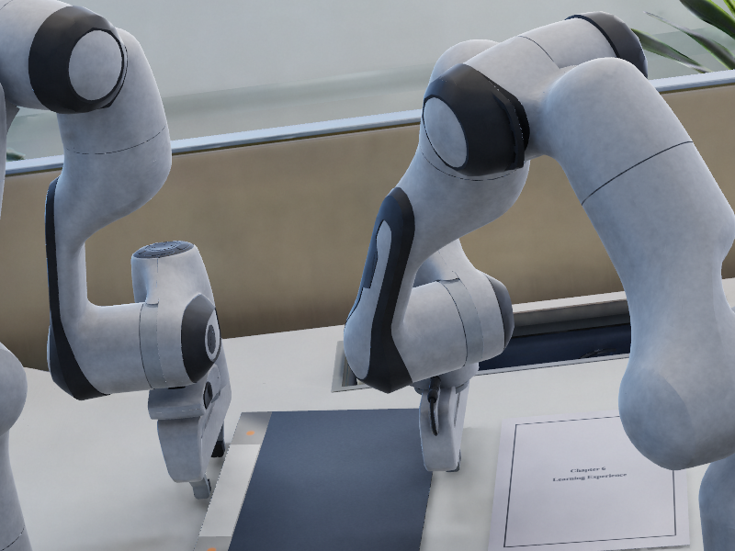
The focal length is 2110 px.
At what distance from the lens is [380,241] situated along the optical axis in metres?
2.123

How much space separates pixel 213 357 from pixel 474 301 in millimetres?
299

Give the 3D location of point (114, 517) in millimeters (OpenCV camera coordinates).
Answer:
(-292, 279, 2436)

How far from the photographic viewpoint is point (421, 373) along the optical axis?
2.214 m

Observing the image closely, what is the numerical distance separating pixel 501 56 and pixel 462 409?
62.0 centimetres

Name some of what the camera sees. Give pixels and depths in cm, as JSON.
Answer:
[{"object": "dark blue folder", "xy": [294, 506], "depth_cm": 236.6}]

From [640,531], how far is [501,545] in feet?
0.485

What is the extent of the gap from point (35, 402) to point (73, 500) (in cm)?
28.2

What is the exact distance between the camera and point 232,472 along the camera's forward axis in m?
2.446

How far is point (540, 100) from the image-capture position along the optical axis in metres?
1.850

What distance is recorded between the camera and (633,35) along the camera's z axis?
6.330 feet

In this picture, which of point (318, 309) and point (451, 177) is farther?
point (318, 309)

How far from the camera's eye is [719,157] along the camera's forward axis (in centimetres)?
271.2

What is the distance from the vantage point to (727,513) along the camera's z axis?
182.6 cm

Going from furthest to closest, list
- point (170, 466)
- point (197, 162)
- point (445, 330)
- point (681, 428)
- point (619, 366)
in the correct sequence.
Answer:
point (197, 162)
point (619, 366)
point (170, 466)
point (445, 330)
point (681, 428)

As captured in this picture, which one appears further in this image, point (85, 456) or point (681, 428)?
point (85, 456)

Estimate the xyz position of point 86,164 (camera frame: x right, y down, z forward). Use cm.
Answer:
(-28.6, -11.3, 214.9)

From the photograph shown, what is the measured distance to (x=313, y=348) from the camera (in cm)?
275.2
